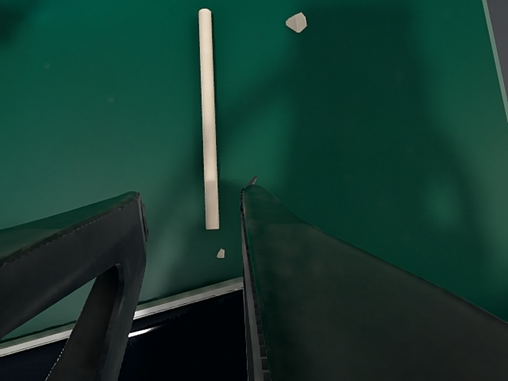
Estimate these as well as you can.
Q1. In the wrist camera image, what side-to-side and up-down translation aligns the tool tip with the surface at <151, 34>?
A1. Centering the claw on the surface at <151, 34> means moving it 2.5 cm to the left and 2.8 cm up.

Q2. How far back from the lens is the surface at <151, 34>?
A2. The distance between the lens and the surface at <151, 34> is 14.3 cm.

Q3. What offset, measured in the gripper's frame, separates the fingertips from the surface at <246, 48>?
A3. I can touch the surface at <246, 48> with my fingertips by moving 1.1 cm to the right, 2.4 cm up and 7.6 cm forward.

Q4. Based on the wrist camera, what up or down move of the end effector aligns it with the surface at <44, 63>?
A4. To line the gripper up with the surface at <44, 63> in its own frame, it must move 2.0 cm up.

Q5. Is the surface at <44, 63> found on the right side of the jaws from the camera's view?
A5. no

Q6. Given the gripper's current pointing direction, how far ahead of the fingertips is the surface at <44, 63>?
A6. Projected onto the approach axis, the distance from the fingertips to the surface at <44, 63> comes to 7.0 cm.

